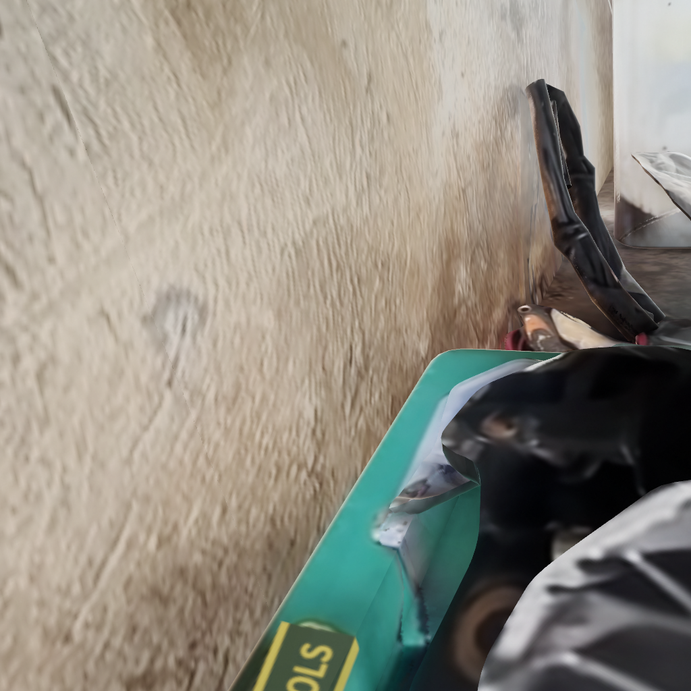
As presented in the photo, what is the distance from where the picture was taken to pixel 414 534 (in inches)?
8.53

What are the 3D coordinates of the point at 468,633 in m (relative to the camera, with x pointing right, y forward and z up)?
(0.031, 0.159, -0.072)

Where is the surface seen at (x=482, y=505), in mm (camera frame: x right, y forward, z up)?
(37, 174, -44)

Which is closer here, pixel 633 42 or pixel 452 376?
pixel 452 376

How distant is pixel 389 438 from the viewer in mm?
258

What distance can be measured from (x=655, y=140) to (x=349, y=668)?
2.513 feet

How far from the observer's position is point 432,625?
202mm

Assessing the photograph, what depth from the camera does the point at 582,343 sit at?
58.5 cm

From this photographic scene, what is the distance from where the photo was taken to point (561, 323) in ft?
2.018

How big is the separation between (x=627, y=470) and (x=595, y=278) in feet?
1.419

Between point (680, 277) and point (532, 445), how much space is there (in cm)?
66.8

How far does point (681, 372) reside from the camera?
18.3 cm

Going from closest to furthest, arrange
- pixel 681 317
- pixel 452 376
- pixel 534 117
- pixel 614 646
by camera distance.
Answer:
pixel 614 646 → pixel 452 376 → pixel 534 117 → pixel 681 317

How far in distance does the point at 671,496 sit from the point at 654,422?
75 mm

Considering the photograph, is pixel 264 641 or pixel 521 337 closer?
pixel 264 641

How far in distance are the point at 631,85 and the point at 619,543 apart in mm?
779

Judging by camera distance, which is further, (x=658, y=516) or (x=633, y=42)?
(x=633, y=42)

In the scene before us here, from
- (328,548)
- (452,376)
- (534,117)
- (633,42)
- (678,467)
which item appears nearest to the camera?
(678,467)

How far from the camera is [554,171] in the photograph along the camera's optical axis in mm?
581

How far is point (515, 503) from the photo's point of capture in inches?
6.86

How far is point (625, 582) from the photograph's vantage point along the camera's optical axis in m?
0.103

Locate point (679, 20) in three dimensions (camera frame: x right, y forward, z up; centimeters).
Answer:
(36.1, 69.1, 35.1)
